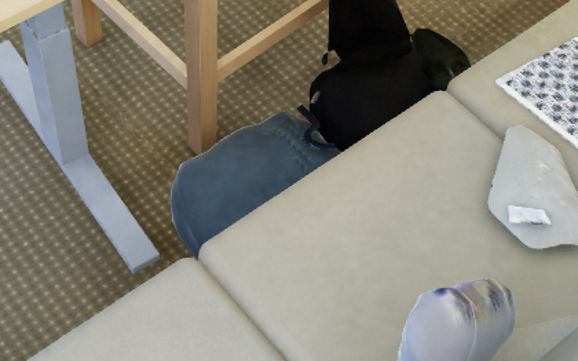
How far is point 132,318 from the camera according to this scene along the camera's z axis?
1630 millimetres

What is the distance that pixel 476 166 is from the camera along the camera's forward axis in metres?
1.83

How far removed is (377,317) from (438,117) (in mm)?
420

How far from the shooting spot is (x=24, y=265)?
2.19 m

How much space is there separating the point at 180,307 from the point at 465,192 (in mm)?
526

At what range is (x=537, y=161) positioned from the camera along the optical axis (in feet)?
5.92

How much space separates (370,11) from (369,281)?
25.14 inches

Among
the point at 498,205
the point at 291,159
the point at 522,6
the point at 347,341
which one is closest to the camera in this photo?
the point at 347,341

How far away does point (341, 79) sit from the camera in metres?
2.18

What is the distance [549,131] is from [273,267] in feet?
1.89

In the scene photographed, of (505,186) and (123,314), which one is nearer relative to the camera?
(123,314)

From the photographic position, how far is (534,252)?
1.74 m

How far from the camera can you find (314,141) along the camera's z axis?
2.11m

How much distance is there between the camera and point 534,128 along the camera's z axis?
188.7 centimetres

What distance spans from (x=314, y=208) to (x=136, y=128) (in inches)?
30.20

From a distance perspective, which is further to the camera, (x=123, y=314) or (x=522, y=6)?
(x=522, y=6)

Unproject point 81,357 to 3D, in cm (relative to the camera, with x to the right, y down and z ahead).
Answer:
(-31.1, 26.6, 159.0)

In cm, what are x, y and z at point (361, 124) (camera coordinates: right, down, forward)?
(14.6, -11.3, 213.1)

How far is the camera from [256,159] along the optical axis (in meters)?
2.08

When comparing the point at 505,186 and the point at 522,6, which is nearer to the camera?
the point at 505,186

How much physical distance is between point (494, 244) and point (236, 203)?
530mm

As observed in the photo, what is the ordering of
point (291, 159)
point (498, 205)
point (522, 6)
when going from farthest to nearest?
1. point (522, 6)
2. point (291, 159)
3. point (498, 205)

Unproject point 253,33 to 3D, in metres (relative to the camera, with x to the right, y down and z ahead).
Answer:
(-0.086, -0.361, 2.586)
